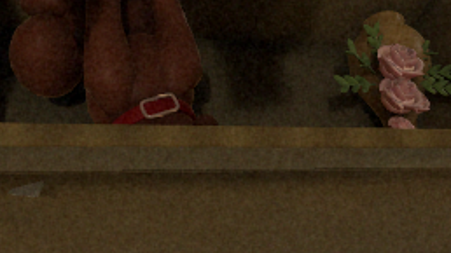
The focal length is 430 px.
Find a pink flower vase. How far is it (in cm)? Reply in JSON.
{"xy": [388, 65], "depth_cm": 22.7}
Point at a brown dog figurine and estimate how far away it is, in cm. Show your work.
Position in the image: (95, 46)
Edges: (10, 41), (195, 41)
Apparent size = 195 - 10 = 185 px
Physical size ≈ 8.3 cm
Depth = focal length × physical size / apparent size = 430 × 8.3 / 185 = 19.3 cm
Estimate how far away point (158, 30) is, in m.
0.210
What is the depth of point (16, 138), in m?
0.043
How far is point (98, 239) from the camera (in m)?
0.153
